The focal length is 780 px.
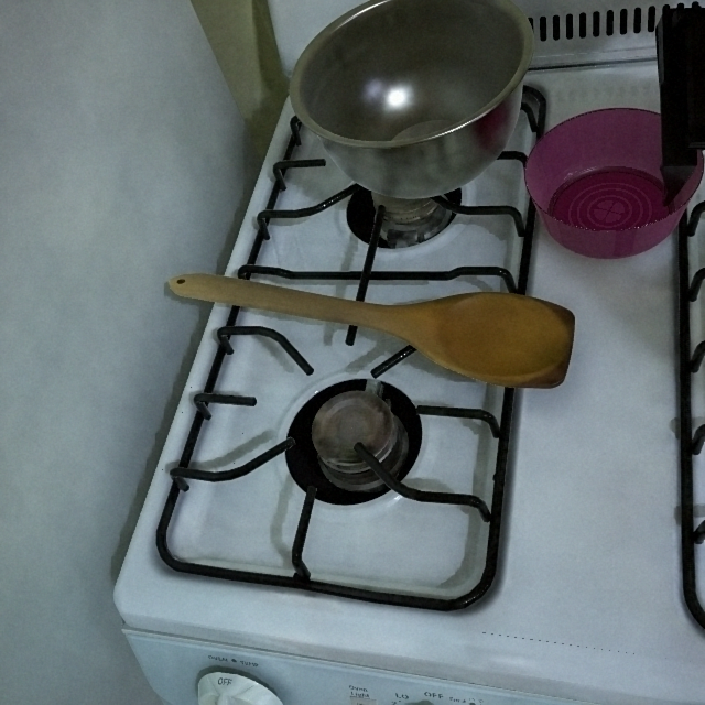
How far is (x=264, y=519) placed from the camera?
1.801 feet

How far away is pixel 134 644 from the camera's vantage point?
532mm

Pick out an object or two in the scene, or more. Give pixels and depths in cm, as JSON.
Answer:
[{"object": "wooden spoon", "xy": [444, 331], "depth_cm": 52.4}, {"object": "steel mixing bowl", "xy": [418, 98], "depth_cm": 65.8}, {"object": "burner grate", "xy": [463, 602], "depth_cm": 45.6}]

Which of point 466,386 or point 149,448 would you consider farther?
point 149,448

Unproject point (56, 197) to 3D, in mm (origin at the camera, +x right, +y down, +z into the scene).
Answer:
(-201, -105, 534)

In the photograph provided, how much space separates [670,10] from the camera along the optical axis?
494mm

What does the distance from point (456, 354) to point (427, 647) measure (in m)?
0.181

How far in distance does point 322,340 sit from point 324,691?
0.257 metres

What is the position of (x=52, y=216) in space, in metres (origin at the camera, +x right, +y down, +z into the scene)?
(-0.203, -0.092, 0.530)

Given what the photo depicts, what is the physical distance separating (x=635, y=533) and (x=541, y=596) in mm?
66

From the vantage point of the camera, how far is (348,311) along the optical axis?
0.549 meters

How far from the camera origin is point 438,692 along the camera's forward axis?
465 mm

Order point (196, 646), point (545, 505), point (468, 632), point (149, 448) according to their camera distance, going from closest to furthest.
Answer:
point (468, 632) < point (545, 505) < point (196, 646) < point (149, 448)

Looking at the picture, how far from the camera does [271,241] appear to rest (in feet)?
2.235

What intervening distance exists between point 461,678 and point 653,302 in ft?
0.912

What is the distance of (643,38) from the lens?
65.4cm

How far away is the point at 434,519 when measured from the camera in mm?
518

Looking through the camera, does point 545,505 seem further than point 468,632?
Yes
